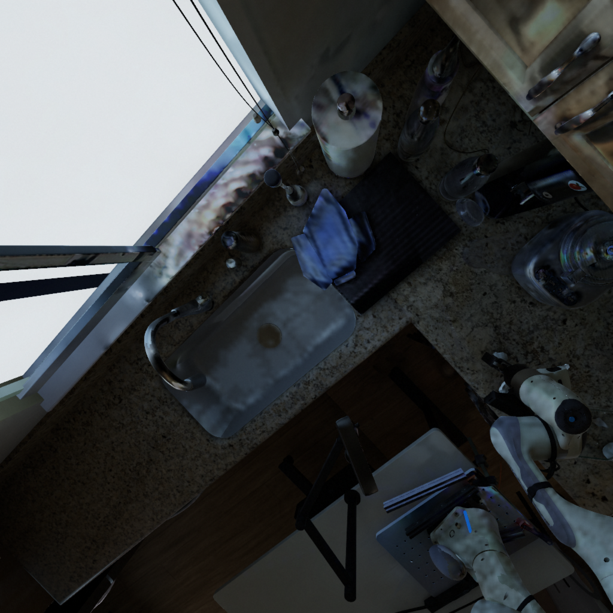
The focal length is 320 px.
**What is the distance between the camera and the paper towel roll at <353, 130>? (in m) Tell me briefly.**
0.69 m or so.

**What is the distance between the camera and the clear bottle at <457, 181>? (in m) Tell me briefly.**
About 0.78 m.

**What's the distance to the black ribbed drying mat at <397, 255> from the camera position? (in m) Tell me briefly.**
Roughly 0.99 m from the viewpoint.

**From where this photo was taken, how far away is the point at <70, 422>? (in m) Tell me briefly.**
It's 1.33 m away.

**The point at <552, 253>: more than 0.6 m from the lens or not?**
Yes.

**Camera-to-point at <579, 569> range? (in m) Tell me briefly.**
About 1.88 m.

